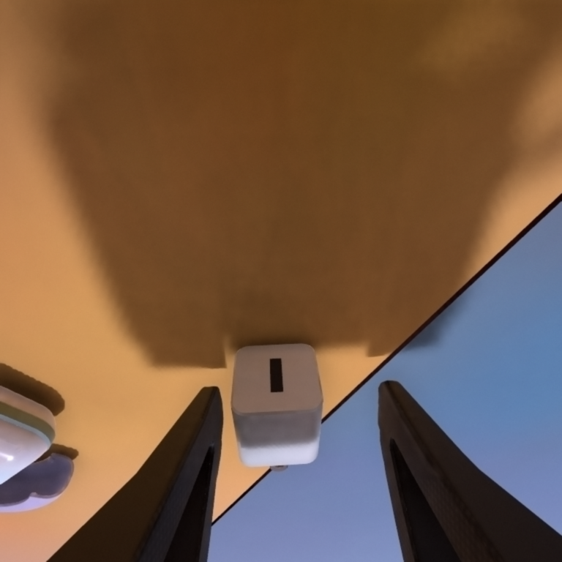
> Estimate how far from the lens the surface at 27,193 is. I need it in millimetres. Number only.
75
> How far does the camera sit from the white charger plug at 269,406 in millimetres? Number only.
86
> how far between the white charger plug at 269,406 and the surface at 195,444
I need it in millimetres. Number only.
21
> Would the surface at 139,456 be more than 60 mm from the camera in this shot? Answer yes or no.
yes
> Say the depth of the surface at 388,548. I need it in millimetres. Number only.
229
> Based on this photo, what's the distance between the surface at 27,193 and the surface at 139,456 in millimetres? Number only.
119
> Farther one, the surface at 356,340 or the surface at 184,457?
surface at 356,340
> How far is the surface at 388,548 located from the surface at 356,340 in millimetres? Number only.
215
